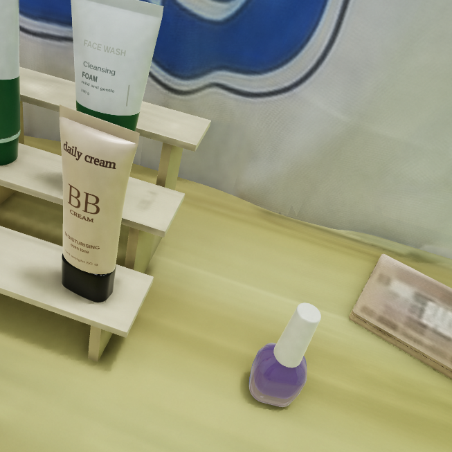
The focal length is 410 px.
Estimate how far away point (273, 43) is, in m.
0.38
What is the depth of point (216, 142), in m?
0.44
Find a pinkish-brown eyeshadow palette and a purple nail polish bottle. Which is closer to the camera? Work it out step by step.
Pinkish-brown eyeshadow palette: at (450, 331), depth ≈ 33.9 cm
Purple nail polish bottle: at (266, 378), depth ≈ 25.3 cm
Comparison: 25.3 < 33.9
Closer to the camera: purple nail polish bottle
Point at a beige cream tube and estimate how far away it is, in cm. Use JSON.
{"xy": [96, 186], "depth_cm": 21.1}
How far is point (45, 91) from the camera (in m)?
0.32
